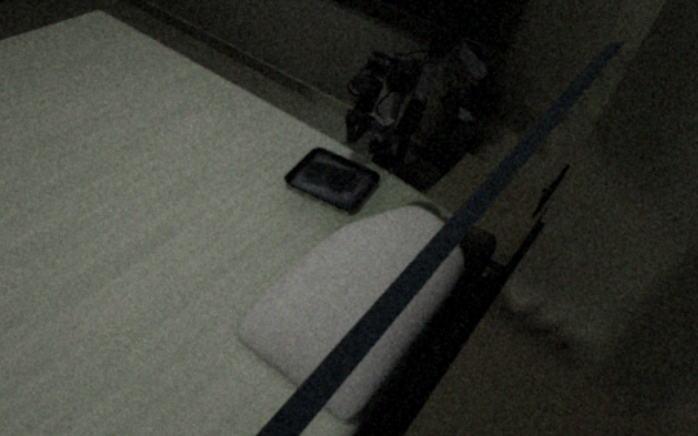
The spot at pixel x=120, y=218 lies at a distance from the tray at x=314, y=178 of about 1.9 ft.
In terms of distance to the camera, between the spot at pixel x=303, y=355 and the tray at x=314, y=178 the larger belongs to the tray at x=314, y=178.
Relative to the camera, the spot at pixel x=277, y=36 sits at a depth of 9.2 ft.
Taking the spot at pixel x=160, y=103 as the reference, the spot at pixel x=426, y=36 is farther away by 1.5 ft.
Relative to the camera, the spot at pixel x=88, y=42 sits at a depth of 6.6 ft.
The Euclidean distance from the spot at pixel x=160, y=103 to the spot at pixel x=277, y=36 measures 4.0 ft.
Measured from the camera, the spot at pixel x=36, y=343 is 3.6 ft away.
